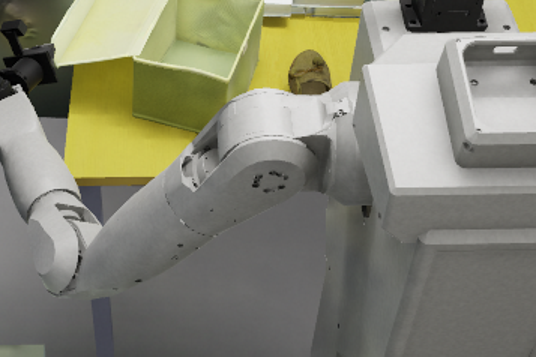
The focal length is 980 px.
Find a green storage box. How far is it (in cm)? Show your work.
Location: (179, 26)
Endpoints: (57, 27), (254, 70)
Span in pixels = √((254 - 57)² + (70 - 27)²) = 202 px
Real span ≈ 41.5 cm
Depth = focal length × real span / span in pixels = 980 × 41.5 / 202 = 201.3 cm
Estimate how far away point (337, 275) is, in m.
1.434
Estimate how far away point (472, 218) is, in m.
0.958
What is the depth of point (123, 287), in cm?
139.3
